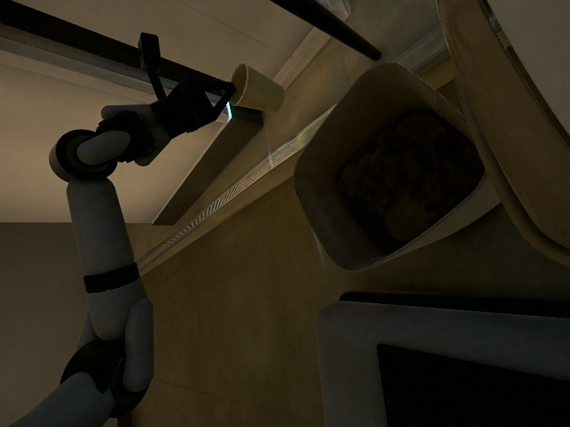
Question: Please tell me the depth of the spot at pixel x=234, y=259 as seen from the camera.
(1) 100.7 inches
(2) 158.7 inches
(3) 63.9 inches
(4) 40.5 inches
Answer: (4) 40.5 inches

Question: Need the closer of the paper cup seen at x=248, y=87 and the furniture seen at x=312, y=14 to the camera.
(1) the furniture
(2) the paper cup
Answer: (1) the furniture

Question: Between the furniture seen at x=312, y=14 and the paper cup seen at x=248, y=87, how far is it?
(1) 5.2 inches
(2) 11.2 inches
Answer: (1) 5.2 inches

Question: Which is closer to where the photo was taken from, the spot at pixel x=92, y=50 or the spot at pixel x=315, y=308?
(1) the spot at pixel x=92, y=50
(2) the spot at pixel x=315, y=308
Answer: (1) the spot at pixel x=92, y=50

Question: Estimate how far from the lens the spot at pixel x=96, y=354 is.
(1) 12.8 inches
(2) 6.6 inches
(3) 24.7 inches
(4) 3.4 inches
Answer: (1) 12.8 inches

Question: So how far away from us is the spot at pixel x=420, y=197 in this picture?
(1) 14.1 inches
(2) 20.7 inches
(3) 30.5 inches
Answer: (1) 14.1 inches

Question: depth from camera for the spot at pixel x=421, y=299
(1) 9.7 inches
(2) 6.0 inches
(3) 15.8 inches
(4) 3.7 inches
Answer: (3) 15.8 inches

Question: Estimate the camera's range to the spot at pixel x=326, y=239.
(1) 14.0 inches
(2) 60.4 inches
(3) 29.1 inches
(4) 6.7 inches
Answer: (1) 14.0 inches

